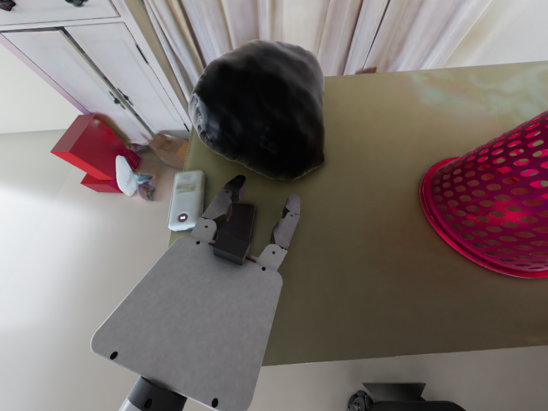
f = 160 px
The white power bank at pixel (189, 191) — depth? Reply in plain English. -> The white power bank at pixel (189, 191) sits about 38.4 cm away.
Quick sanity check: the pink wastebasket at pixel (444, 230) more than 66 cm out from the camera? Yes or no? -> No.
the small carton at pixel (167, 145) or the black bin bag at pixel (234, 100) nearer to camera
Reply in plain English. -> The black bin bag is in front.
In this picture, how far from the camera is the surface at (413, 36)? Reply in plain English. -> I'd estimate 110.4 cm.
Give me the depth of the surface at (261, 234). Reply in plain English. -> Close to 36.2 cm.
How far away does the surface at (459, 110) sit from the point where this was shot? Reply in plain English. -> Its depth is about 50.6 cm.
What's the camera depth reading for the surface at (68, 65)? Reply in plain English. -> It's about 87.8 cm away.
The white power bank at pixel (189, 191) is how far from the black bin bag at pixel (234, 100)? Reply in plain English. -> Roughly 22.3 cm in a straight line.
